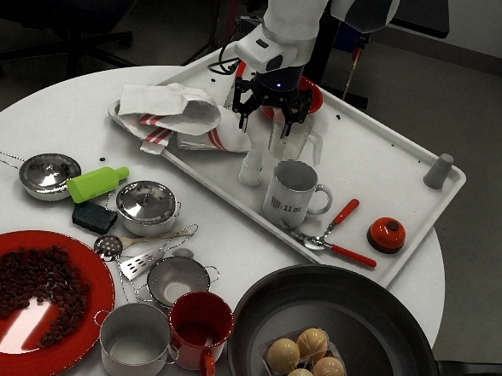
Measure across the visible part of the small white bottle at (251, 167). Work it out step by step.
True size ~ 7.7 cm
Endpoints: (246, 185), (258, 149)
Size in pixels = sqrt((258 - 246)**2 + (185 - 149)**2) = 38 px
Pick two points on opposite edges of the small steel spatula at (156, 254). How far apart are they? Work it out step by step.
True size ~ 14.1 cm
Endpoints: (124, 272), (194, 233)
Size in pixels = sqrt((194 - 124)**2 + (272 - 233)**2) = 80 px
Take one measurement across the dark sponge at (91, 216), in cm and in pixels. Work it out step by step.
True size ~ 7.0 cm
Endpoints: (73, 210), (113, 224)
Size in pixels = sqrt((113 - 73)**2 + (224 - 210)**2) = 42 px
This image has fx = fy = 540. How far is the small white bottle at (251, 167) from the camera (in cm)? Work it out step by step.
Depth = focal length * true size / size in pixels = 540 * 7.7 / 38 = 109.4 cm
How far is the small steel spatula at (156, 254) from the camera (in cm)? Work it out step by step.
Depth = focal length * true size / size in pixels = 540 * 14.1 / 80 = 95.2 cm
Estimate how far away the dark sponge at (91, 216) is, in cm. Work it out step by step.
Depth = focal length * true size / size in pixels = 540 * 7.0 / 42 = 90.0 cm
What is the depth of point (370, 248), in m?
1.00
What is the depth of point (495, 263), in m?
2.07
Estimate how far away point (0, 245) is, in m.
0.83
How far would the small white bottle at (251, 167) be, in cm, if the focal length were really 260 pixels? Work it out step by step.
Depth = focal length * true size / size in pixels = 260 * 7.7 / 38 = 52.7 cm
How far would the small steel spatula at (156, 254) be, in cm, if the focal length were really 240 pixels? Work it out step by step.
Depth = focal length * true size / size in pixels = 240 * 14.1 / 80 = 42.3 cm
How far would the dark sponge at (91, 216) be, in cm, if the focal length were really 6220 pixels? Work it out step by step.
Depth = focal length * true size / size in pixels = 6220 * 7.0 / 42 = 1036.7 cm
